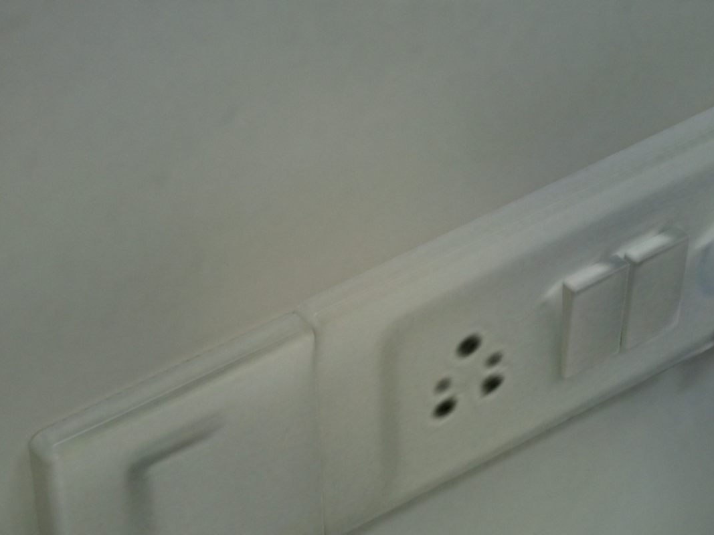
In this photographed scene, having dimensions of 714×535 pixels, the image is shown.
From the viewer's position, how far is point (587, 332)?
1.032 metres

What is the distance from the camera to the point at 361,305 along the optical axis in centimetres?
97.0

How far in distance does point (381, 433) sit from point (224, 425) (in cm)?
6.5

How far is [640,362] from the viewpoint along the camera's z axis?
41.90 inches

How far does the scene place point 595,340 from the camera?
1.037 meters

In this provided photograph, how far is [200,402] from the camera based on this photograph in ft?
3.111

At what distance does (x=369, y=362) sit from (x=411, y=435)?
40 mm

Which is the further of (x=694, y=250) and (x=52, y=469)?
(x=694, y=250)

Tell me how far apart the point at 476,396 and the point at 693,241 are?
0.086 metres

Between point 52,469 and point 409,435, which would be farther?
point 409,435

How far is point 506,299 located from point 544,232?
2.4cm

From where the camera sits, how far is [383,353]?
98.7 centimetres

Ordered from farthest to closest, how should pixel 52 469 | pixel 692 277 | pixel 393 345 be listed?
pixel 692 277, pixel 393 345, pixel 52 469

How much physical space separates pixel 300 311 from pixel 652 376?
0.155 metres

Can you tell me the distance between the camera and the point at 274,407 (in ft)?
3.178

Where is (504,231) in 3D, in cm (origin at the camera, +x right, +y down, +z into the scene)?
(4.3, -1.1, 99.1)

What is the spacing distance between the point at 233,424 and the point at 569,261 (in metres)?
0.122

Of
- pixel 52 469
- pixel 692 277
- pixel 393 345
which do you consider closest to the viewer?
pixel 52 469

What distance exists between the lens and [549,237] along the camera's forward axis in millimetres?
1003

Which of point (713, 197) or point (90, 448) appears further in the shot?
point (713, 197)

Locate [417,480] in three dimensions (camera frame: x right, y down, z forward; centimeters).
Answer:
(1.8, 6.5, 102.9)

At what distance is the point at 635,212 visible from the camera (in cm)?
102.1

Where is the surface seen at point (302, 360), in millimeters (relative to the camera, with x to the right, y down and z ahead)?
(-16, 27, 965)
